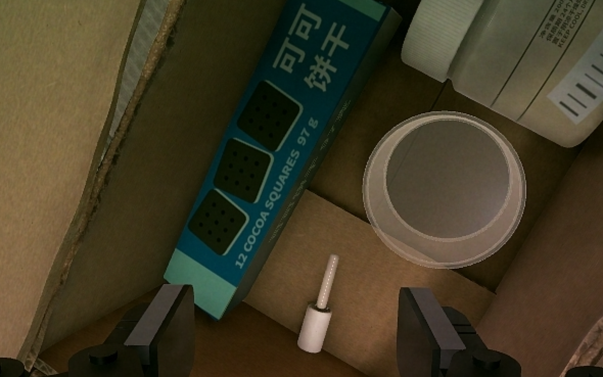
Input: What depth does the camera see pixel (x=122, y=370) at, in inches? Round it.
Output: Roughly 4 in.
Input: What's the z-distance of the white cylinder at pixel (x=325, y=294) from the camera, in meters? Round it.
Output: Close to 0.39 m.
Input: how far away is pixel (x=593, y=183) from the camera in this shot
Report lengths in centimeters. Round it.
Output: About 30 cm from the camera.
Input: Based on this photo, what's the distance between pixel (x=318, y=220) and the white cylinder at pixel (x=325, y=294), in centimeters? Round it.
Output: ~5 cm
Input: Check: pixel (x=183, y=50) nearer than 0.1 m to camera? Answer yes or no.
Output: no
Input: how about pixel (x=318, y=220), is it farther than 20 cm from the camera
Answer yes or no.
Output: yes
